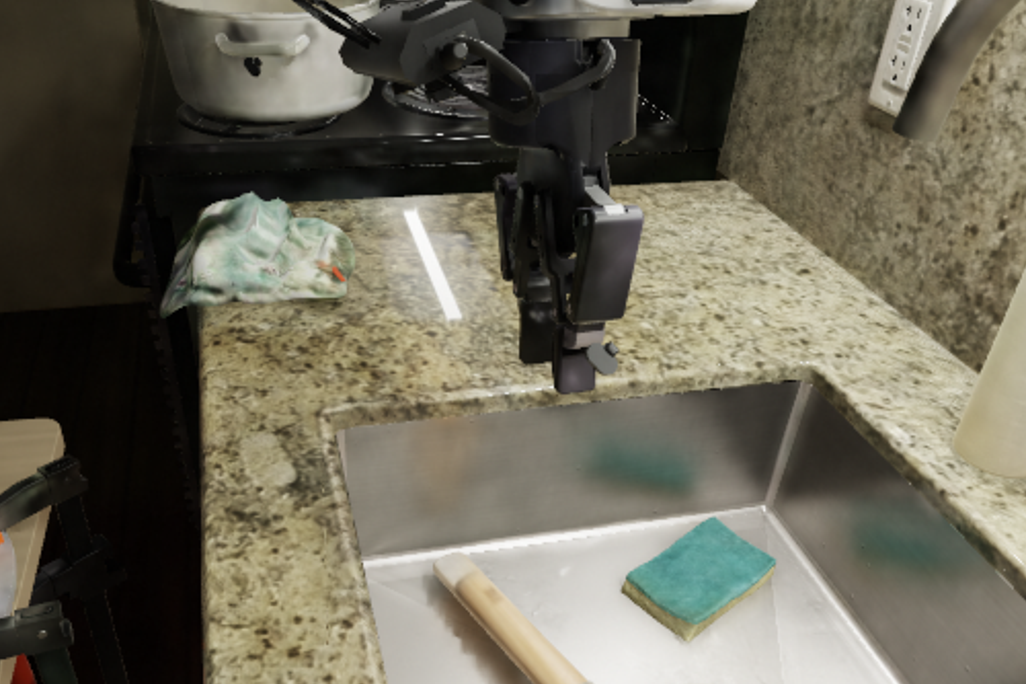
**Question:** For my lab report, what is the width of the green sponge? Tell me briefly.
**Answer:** 7.2 centimeters wide.

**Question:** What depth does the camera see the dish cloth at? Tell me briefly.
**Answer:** Maybe 80.1 centimeters.

